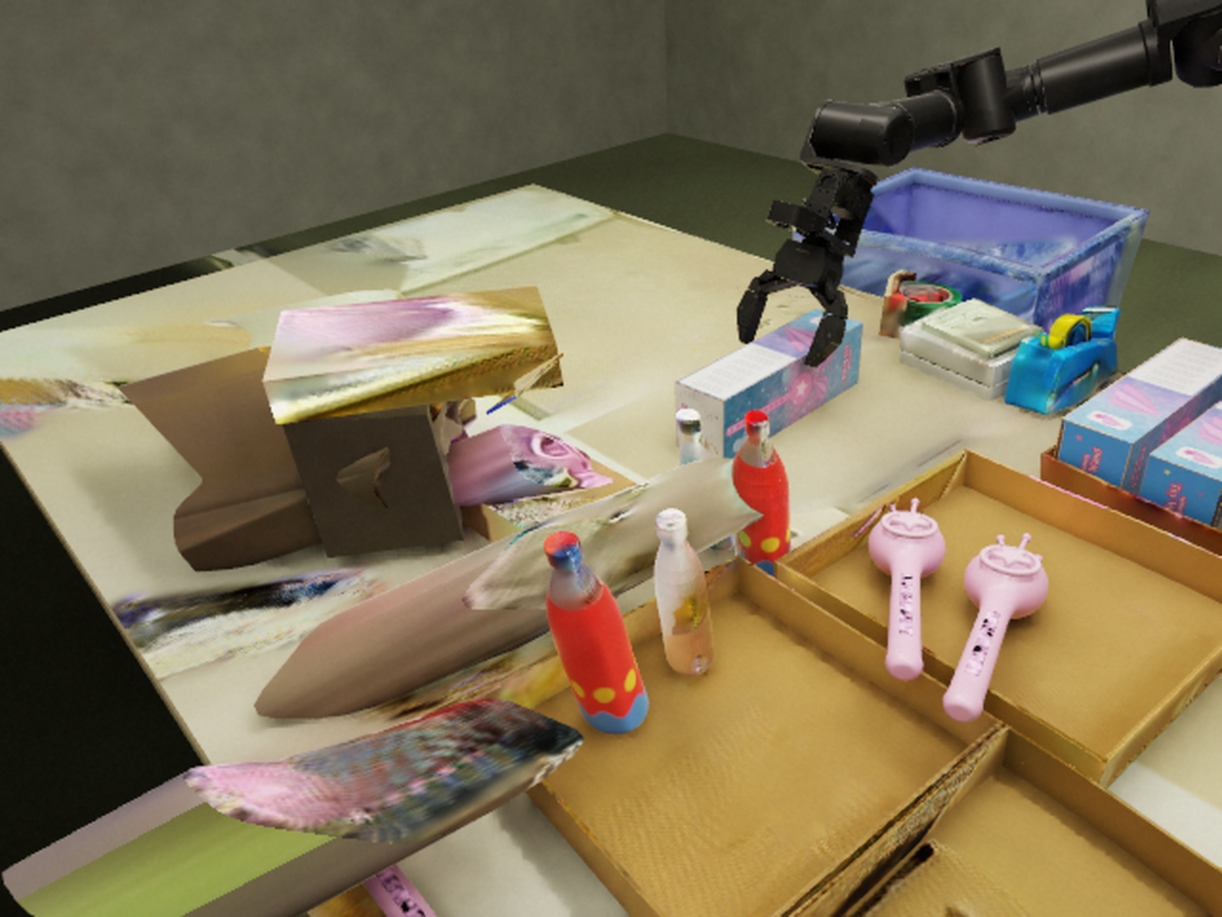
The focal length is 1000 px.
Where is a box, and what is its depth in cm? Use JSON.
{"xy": [319, 365], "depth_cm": 107.1}
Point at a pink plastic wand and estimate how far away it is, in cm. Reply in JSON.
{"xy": [907, 537], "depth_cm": 106.7}
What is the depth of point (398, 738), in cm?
80.9
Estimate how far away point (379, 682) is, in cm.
97.4
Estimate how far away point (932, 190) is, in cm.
210.9
